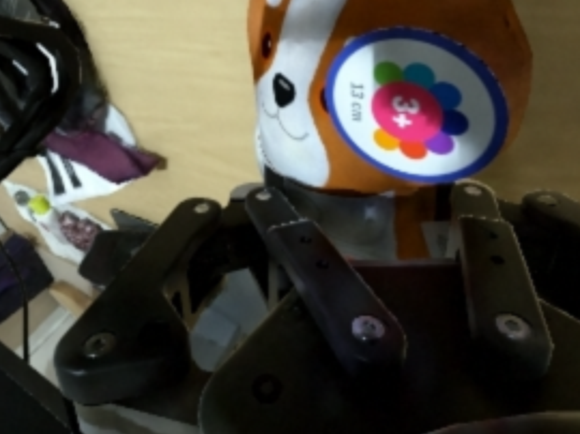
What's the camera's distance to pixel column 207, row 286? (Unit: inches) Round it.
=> 5 inches
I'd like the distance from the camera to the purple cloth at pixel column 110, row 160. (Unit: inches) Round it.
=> 14 inches
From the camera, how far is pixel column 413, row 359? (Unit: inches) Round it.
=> 3 inches
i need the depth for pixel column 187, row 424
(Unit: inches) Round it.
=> 3 inches
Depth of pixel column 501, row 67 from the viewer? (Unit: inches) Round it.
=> 3 inches
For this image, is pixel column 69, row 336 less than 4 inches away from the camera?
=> yes
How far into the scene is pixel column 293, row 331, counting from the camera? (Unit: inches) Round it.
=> 3 inches
